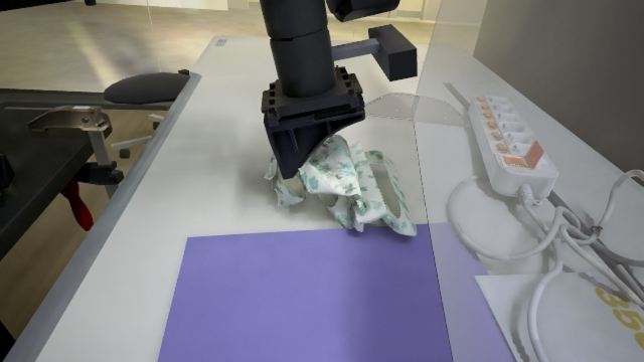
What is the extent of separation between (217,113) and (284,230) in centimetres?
33.9

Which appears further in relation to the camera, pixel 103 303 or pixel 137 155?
pixel 137 155

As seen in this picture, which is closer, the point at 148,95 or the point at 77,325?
the point at 77,325

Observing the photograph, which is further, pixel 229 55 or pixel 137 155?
pixel 137 155

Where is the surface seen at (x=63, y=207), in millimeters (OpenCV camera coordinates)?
(-1056, 109, 1511)

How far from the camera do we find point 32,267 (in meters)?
1.254

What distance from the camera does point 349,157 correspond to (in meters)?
0.440

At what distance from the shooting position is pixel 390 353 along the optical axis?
313 mm

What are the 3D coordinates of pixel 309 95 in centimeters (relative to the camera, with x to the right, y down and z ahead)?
(-1.2, -8.2, 35.0)

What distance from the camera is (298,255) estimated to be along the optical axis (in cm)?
39.8

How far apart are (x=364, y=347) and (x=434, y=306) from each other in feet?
0.276

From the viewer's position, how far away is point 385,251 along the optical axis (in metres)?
0.411

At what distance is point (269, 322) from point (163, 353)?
0.088 meters

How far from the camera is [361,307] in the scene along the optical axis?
13.76 inches

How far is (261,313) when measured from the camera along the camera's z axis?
33.8 centimetres

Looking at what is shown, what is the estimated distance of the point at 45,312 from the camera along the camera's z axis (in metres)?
0.334

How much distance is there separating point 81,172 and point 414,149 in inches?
20.86
